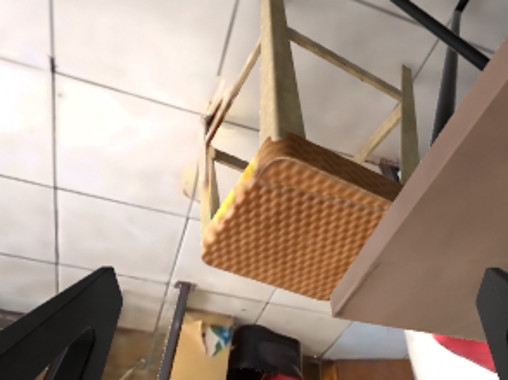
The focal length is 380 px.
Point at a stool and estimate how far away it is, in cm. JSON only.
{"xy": [273, 232], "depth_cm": 59.1}
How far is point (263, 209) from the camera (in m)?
0.558
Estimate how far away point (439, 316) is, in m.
0.247
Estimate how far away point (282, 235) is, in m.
0.597
